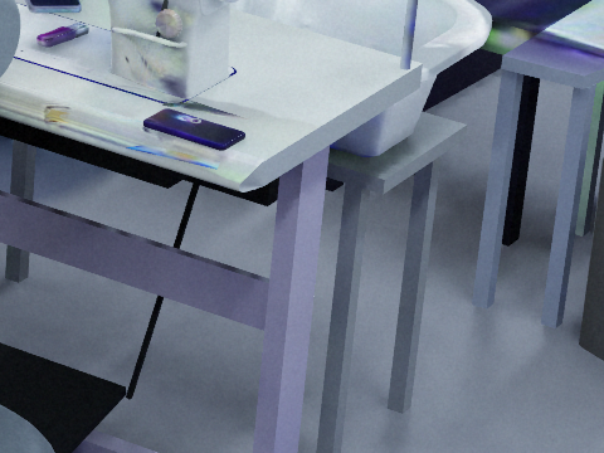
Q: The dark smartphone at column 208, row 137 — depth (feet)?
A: Somewhere near 14.4 feet.
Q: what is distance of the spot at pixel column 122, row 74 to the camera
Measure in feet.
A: 15.0 feet, roughly.
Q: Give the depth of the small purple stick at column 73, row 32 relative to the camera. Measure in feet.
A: Roughly 15.4 feet.
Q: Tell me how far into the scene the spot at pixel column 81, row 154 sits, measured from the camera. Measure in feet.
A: It's about 15.2 feet away.
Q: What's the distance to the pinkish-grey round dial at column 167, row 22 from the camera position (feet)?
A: Looks like 14.7 feet.
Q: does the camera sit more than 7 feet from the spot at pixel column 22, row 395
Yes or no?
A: Yes
